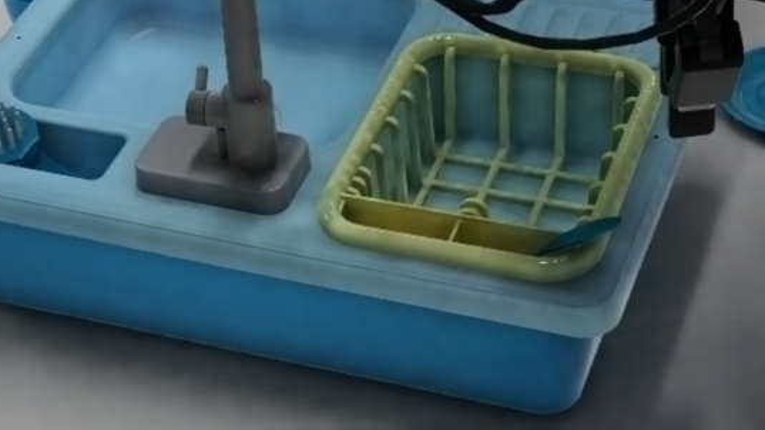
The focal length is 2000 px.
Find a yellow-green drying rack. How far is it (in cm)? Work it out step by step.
Pixel: (512, 249)
Edges: (359, 128), (630, 178)
Apparent size = sqrt((630 - 359)**2 + (178 - 128)**2) = 276 px
Actual size ~ 14.2 cm
Distance from the camera = focal length * actual size / apparent size = 2000 * 14.2 / 276 = 102.9 cm
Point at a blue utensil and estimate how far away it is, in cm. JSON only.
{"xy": [600, 225], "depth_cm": 93.6}
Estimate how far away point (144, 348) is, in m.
1.07
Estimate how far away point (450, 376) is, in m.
1.00
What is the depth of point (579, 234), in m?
0.94
